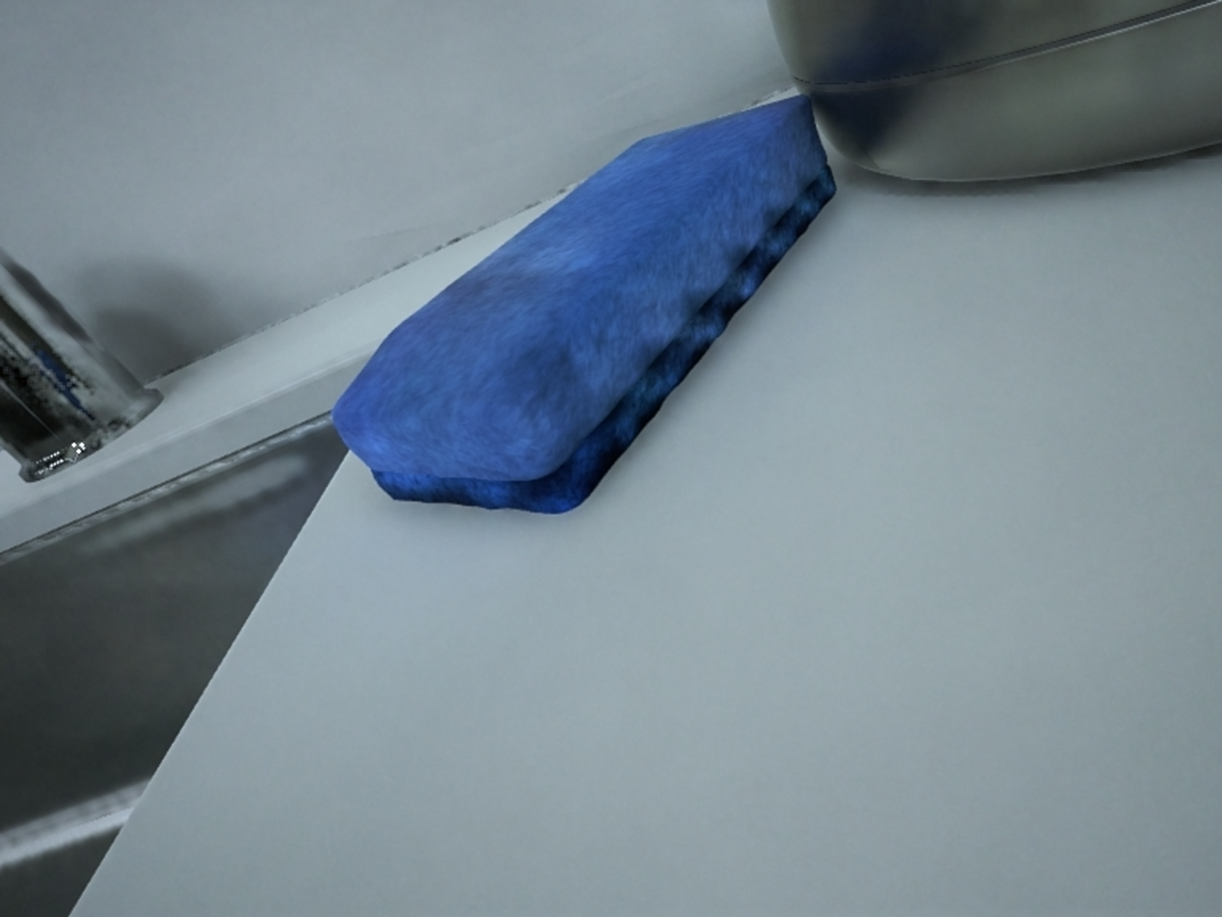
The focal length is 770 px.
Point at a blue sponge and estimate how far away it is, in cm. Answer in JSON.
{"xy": [705, 210], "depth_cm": 13.2}
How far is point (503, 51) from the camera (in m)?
0.272
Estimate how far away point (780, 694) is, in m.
0.070
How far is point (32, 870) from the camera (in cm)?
33.3
